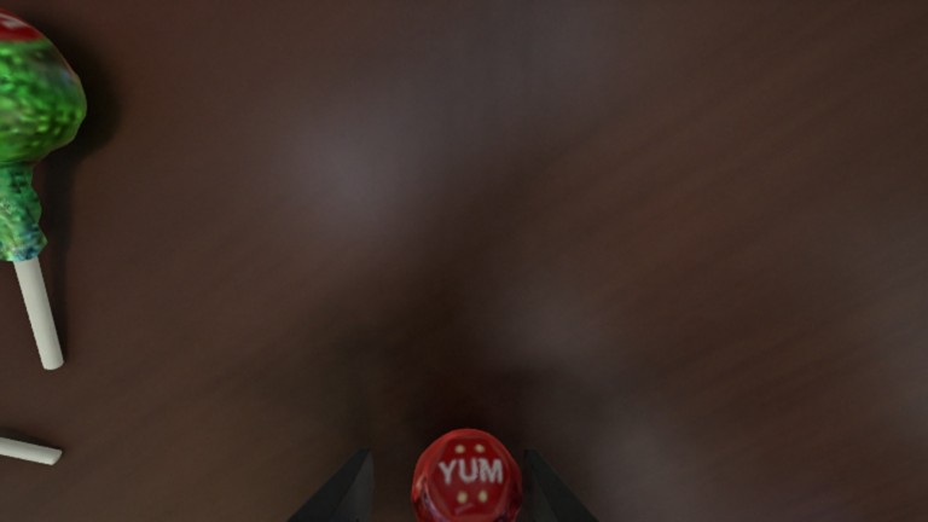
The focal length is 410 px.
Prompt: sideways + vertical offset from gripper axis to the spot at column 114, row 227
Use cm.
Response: left 7.4 centimeters / up 6.0 centimeters

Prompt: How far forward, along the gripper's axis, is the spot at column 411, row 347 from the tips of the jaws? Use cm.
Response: ~0.8 centimeters

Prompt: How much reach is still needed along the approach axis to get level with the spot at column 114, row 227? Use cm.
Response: ~0.8 centimeters

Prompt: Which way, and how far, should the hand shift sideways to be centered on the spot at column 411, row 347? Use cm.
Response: left 0.9 centimeters

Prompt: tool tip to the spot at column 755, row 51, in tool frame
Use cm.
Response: right 6.0 centimeters / up 9.5 centimeters / forward 0.6 centimeters

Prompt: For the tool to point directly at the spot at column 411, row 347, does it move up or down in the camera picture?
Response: up

